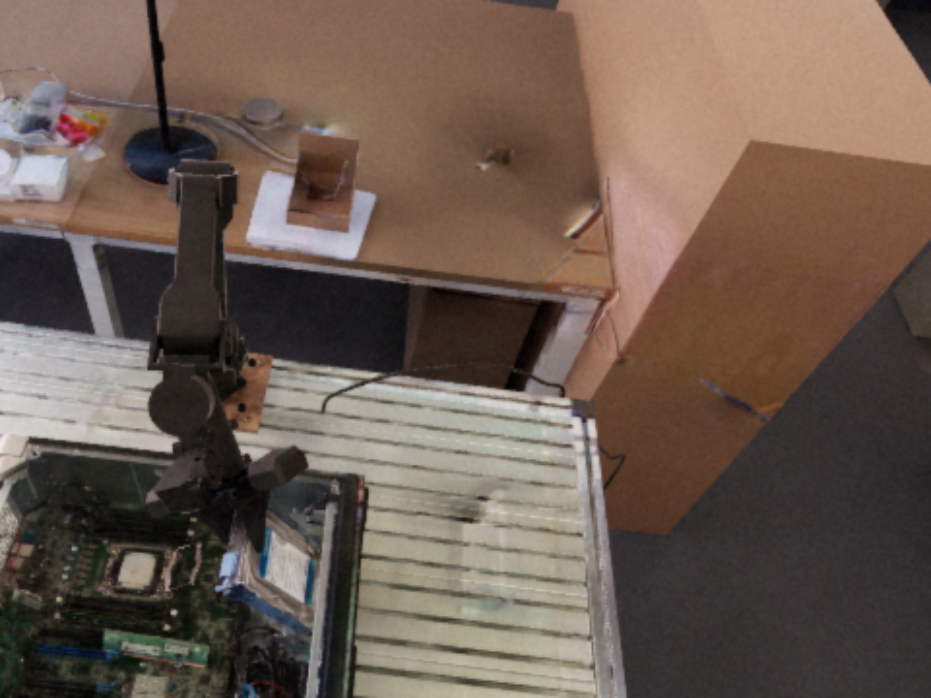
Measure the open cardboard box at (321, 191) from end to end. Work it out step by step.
Real span ≈ 19.3 cm
Edge pixels: (317, 228), (329, 136)
Span in pixels = sqrt((329 - 317)^2 + (228 - 136)^2) = 93 px
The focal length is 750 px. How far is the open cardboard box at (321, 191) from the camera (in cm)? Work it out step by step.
Distance = focal length * real span / span in pixels = 750 * 19.3 / 93 = 155.6 cm
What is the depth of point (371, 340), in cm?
243.2
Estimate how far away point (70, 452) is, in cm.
94.1
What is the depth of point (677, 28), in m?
1.468
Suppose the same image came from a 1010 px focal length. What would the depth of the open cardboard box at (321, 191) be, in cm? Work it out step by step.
Distance = focal length * real span / span in pixels = 1010 * 19.3 / 93 = 209.6 cm
